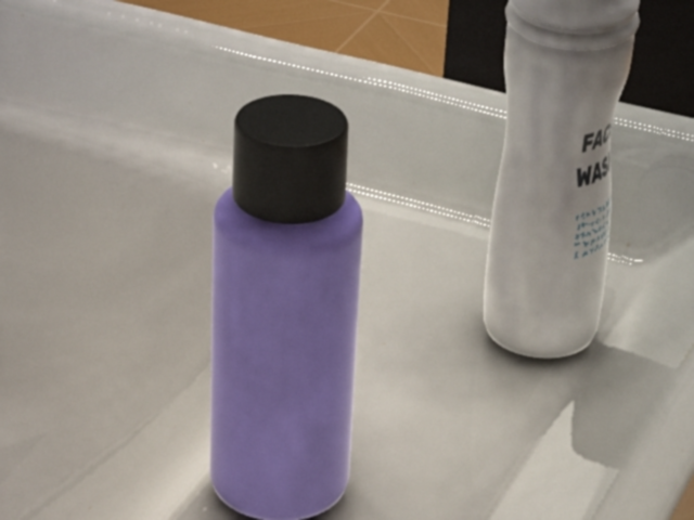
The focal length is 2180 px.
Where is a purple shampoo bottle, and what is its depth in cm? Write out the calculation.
Position in the image: (303, 385)
Opposite edges: (211, 352), (355, 356)
Size in pixels = √((355 − 211)² + (356 − 352)²) = 144 px
True size ≈ 4.0 cm
Depth = focal length × true size / size in pixels = 2180 × 4.0 / 144 = 60.6 cm
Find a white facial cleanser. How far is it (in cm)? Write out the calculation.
Position in the image: (561, 128)
Opposite edges: (499, 172), (611, 180)
Size in pixels = √((611 − 499)² + (180 − 172)²) = 112 px
True size ≈ 3.5 cm
Depth = focal length × true size / size in pixels = 2180 × 3.5 / 112 = 68.1 cm
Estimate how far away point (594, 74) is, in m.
0.64
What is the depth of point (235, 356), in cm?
59.5
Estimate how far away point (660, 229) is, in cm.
75.2
